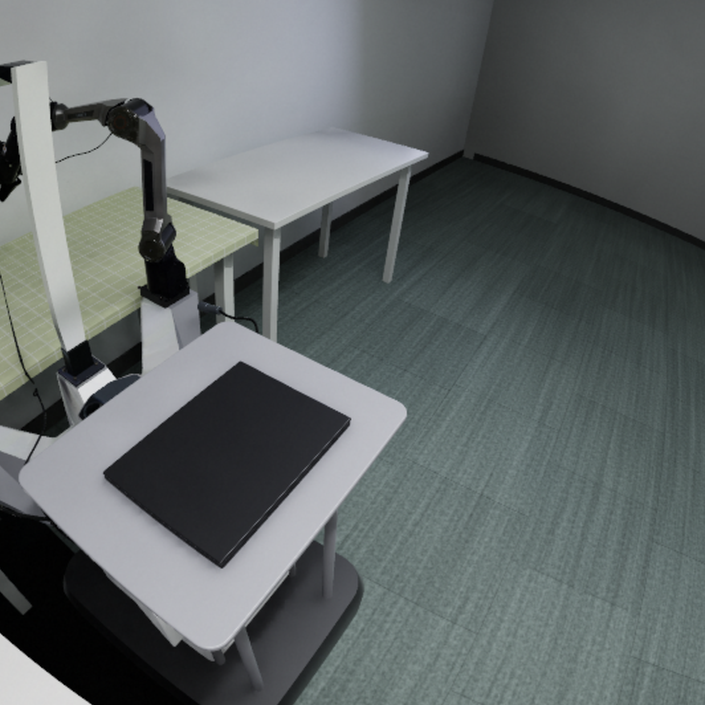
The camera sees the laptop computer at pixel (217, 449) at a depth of 72 centimeters.
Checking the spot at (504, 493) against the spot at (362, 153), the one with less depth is the spot at (504, 493).
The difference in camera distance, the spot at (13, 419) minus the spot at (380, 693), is 40 centimeters.
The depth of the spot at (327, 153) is 218 centimeters.
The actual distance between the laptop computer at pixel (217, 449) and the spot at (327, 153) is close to 178 centimeters.
